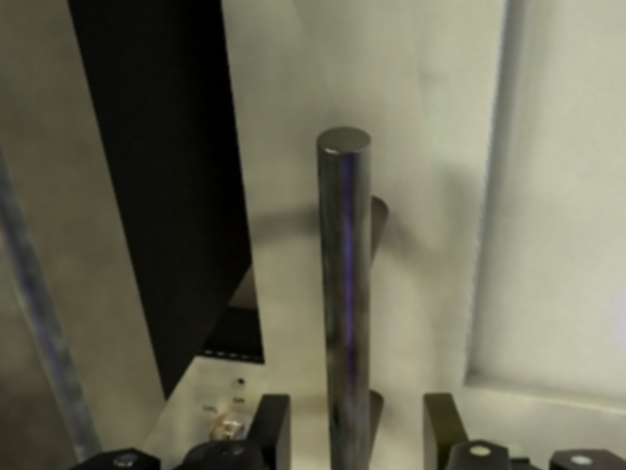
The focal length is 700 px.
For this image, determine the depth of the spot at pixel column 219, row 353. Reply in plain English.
Around 60.9 cm.
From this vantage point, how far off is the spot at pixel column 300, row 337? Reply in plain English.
About 22.7 cm.
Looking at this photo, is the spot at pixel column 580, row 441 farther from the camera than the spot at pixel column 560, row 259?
yes
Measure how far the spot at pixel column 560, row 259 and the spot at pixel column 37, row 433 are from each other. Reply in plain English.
They're about 13.8 cm apart.
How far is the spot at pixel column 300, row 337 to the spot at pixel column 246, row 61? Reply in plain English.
Estimated: 9.3 cm.
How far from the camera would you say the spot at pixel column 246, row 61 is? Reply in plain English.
Estimated at 17.4 cm.
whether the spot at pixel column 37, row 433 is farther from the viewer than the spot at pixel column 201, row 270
no
